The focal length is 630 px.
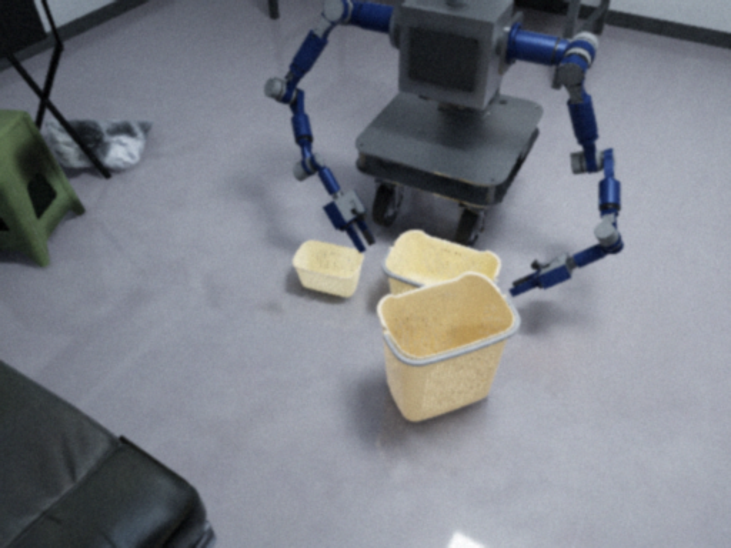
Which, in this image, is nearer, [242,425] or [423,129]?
[242,425]

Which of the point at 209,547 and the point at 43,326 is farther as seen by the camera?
the point at 43,326

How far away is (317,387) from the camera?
5.978ft

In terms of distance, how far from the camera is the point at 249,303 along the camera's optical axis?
206.3 centimetres

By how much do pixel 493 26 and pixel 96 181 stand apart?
1697mm

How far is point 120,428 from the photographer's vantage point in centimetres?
173.3

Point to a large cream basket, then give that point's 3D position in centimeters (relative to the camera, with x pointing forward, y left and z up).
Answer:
(419,393), at (160.8, -13.7, -30.5)

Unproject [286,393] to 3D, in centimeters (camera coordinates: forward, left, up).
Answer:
(180.9, 22.8, -34.3)

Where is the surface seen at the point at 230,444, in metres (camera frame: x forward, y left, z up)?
(1.694, 0.364, -0.460)

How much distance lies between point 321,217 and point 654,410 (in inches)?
51.02

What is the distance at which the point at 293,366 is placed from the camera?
6.162 ft

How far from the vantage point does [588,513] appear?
154.6cm

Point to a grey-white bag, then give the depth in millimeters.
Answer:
(114, 139), 2613 millimeters

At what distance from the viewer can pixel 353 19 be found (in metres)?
1.947

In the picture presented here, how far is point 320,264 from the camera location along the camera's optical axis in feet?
6.999

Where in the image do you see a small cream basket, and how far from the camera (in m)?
(347, 280), 1.981 m

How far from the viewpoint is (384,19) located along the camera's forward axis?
1898 mm

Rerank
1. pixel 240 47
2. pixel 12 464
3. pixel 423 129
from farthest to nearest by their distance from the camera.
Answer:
pixel 240 47 → pixel 423 129 → pixel 12 464

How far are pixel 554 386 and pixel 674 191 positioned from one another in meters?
1.125

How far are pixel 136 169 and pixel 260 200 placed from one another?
0.587 metres
